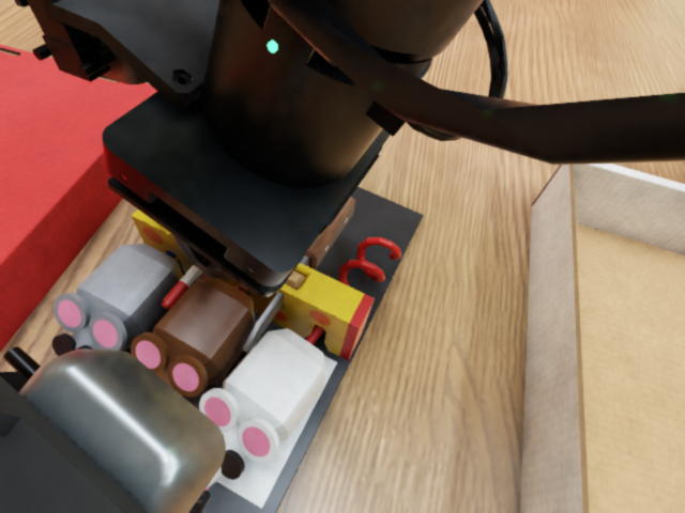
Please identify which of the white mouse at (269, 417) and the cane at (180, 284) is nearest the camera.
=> the white mouse
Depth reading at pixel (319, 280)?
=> 22.6 cm
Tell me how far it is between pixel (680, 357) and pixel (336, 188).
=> 28.5 cm
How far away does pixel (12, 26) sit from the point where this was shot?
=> 41.3 cm
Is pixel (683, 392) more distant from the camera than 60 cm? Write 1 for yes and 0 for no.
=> 0
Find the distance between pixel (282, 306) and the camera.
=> 23.6 cm
